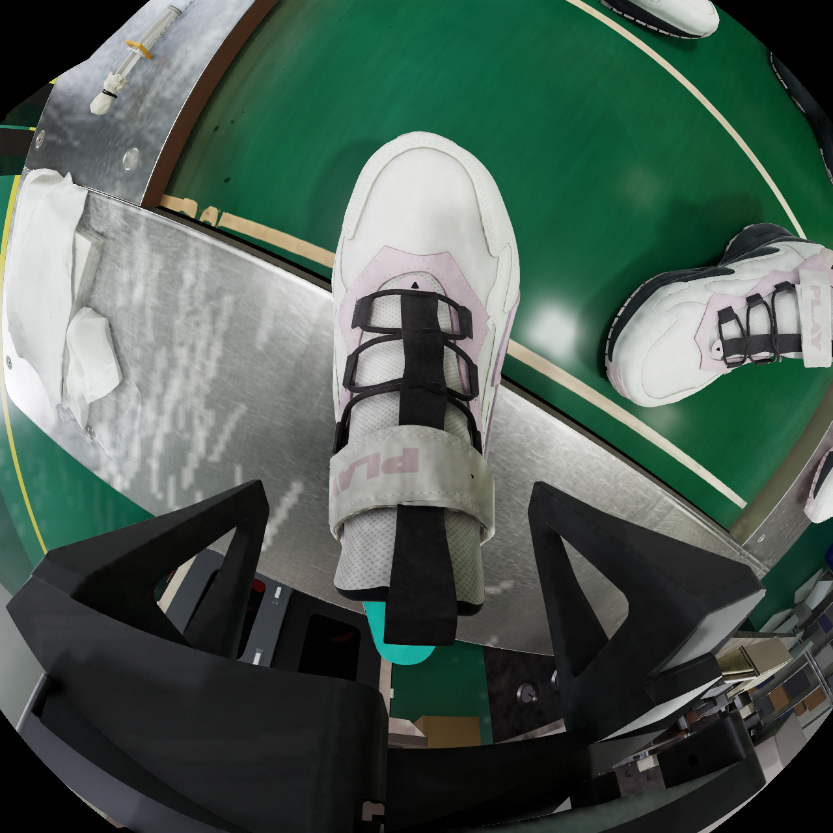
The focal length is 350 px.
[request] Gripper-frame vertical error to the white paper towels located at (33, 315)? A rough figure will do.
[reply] 3 in up
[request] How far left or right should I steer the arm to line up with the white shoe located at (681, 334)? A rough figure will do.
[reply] 7 in right
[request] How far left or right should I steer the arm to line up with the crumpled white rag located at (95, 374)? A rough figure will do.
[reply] 10 in left
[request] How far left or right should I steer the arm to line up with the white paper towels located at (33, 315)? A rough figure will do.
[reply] 14 in left
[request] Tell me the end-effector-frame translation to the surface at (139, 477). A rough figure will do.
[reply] 11 in left; 4 in down; 5 in forward
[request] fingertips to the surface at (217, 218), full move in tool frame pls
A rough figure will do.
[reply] 6 in left; 5 in up; 7 in forward
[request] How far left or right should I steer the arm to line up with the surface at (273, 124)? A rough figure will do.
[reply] 4 in left
